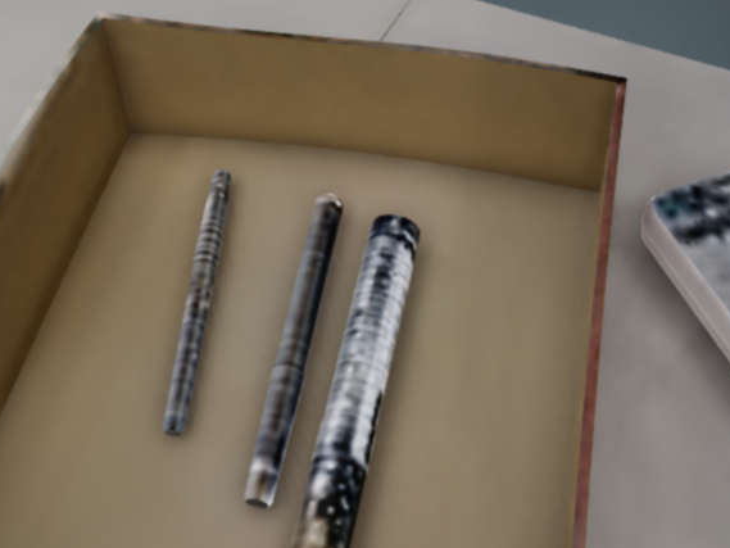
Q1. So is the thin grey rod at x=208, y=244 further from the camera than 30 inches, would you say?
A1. No

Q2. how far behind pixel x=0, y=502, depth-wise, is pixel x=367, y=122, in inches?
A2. 3.0

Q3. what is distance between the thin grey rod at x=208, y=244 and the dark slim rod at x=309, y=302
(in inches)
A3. 2.1

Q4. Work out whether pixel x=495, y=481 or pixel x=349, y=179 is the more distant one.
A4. pixel x=349, y=179

